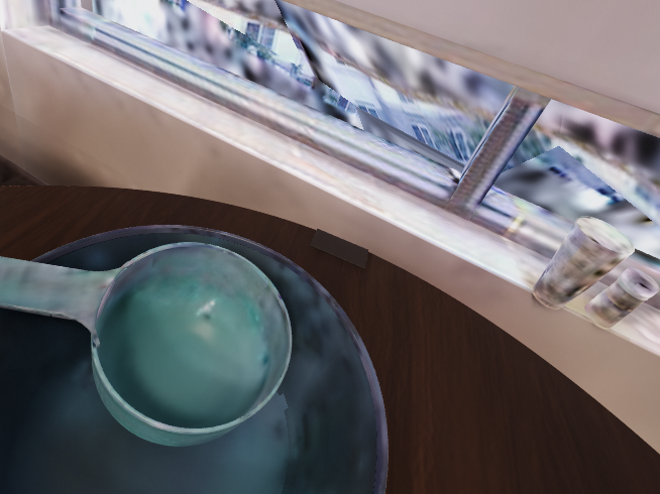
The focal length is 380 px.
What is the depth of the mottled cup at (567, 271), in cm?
61.2
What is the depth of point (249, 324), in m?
0.219
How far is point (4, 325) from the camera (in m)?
0.164
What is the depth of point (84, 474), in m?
0.168
